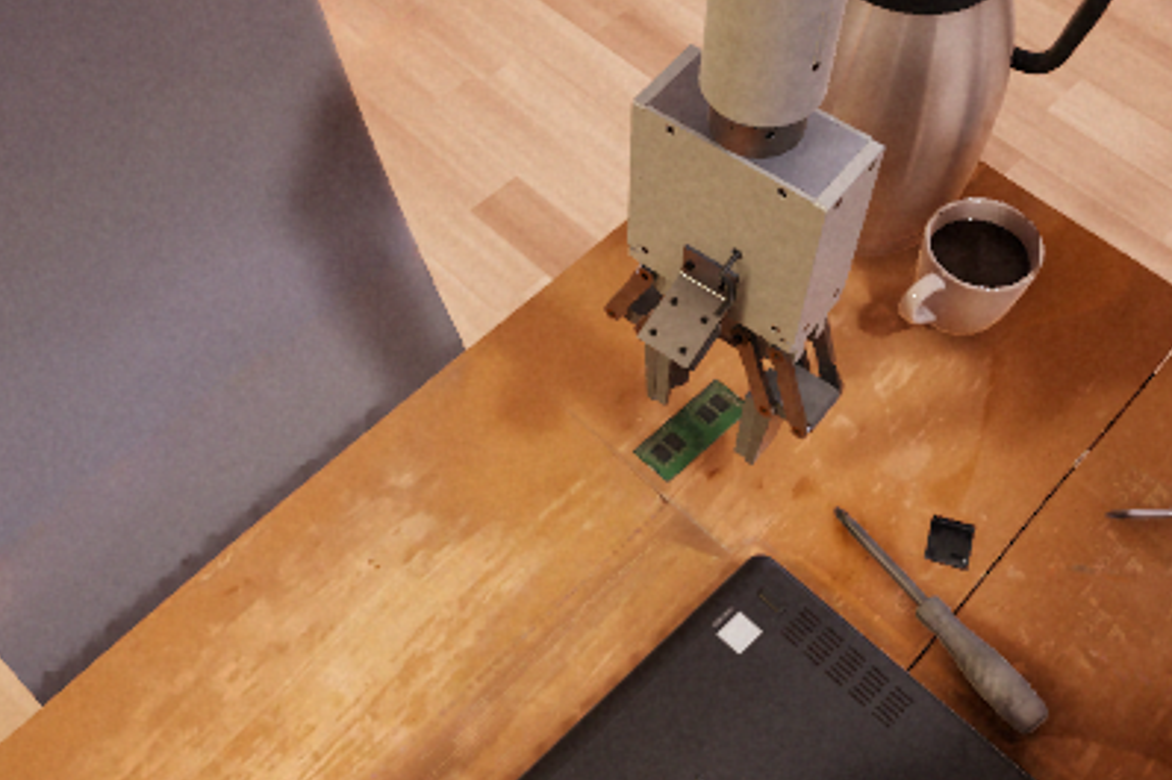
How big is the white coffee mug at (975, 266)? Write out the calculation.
Physical size ~ 7.7 cm
Opposite edges: (953, 332), (998, 203)
Size in the image = sqrt((998 - 953)**2 + (332 - 203)**2) = 137 px
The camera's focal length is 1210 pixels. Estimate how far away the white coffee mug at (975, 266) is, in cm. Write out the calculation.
Distance from the camera = focal length * physical size / size in the image = 1210 * 7.7 / 137 = 68.0 cm
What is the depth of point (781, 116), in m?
0.425
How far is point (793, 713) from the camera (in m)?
0.585
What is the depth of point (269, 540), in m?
0.663
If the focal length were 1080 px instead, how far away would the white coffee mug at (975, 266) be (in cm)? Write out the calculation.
Distance from the camera = focal length * physical size / size in the image = 1080 * 7.7 / 137 = 60.7 cm
